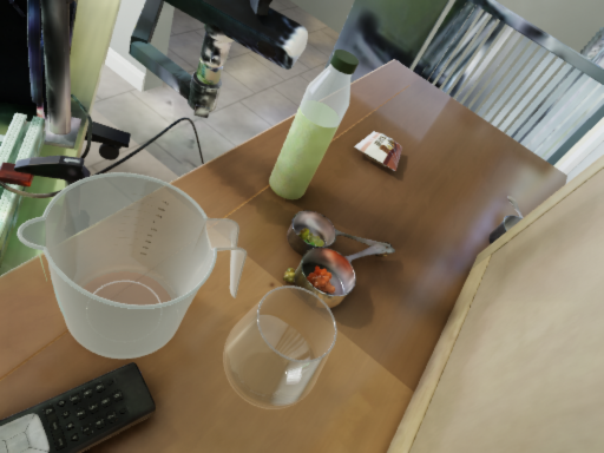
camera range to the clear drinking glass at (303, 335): 45cm
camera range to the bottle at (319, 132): 54cm
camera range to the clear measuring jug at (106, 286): 44cm
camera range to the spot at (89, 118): 72cm
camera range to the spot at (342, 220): 64cm
